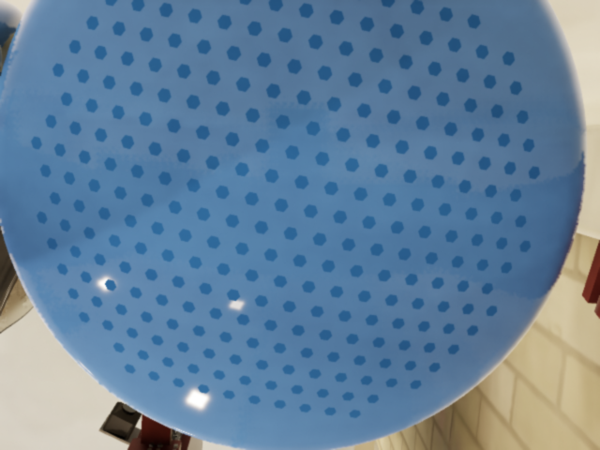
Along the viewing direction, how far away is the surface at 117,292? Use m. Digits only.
0.066

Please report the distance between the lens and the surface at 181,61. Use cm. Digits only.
5.9

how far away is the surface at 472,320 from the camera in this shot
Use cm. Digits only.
6.8

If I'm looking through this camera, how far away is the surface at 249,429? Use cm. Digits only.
7.4

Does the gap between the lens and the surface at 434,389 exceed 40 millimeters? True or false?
True

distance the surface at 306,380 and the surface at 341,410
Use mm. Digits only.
7

